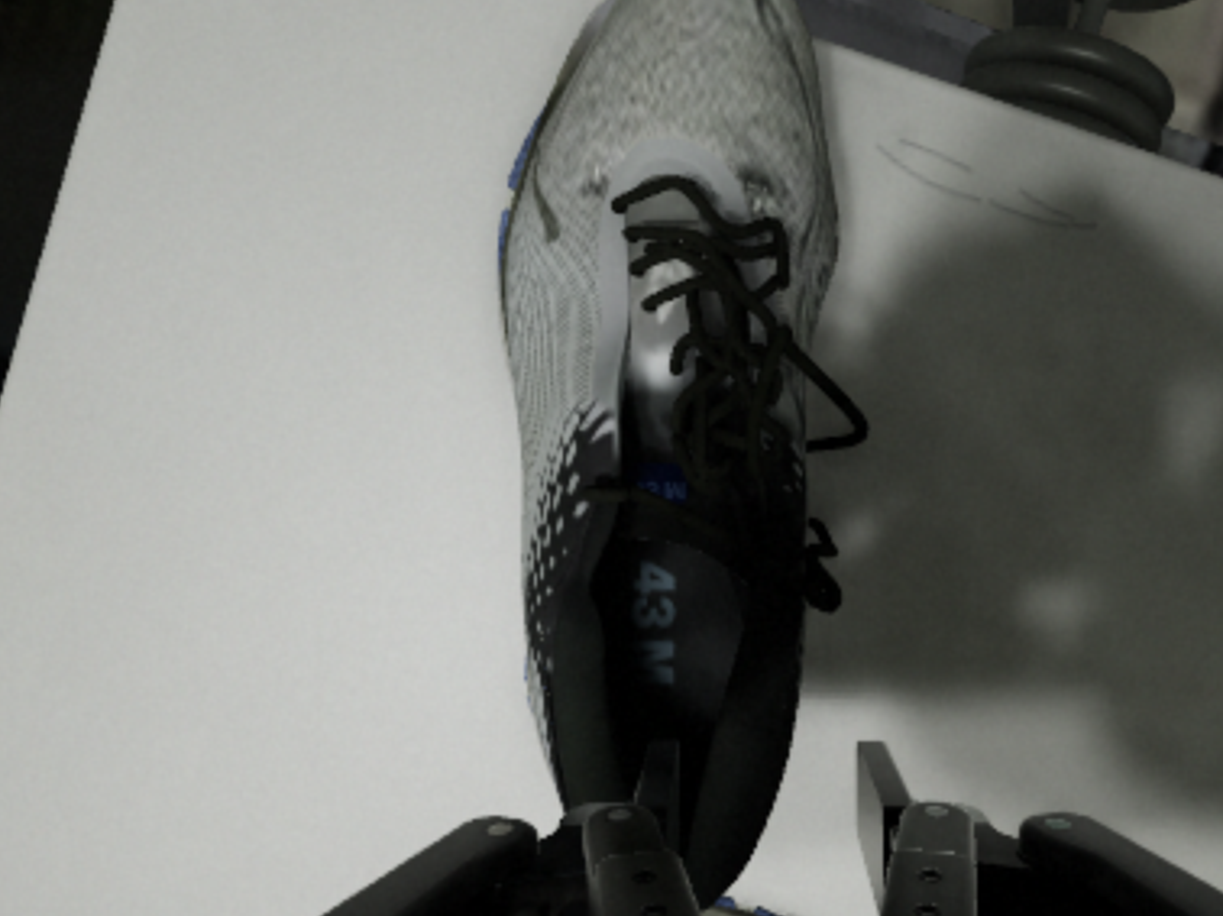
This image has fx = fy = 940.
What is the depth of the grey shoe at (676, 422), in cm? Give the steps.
Physical size ≈ 9.7 cm
Opposite edges: (521, 433), (860, 409)
Size in the image = √((860 - 521)² + (433 - 409)²) = 340 px
Depth = focal length × physical size / size in the image = 940 × 9.7 / 340 = 26.8 cm
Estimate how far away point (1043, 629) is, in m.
0.341
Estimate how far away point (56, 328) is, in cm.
31.9
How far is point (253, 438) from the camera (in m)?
0.324
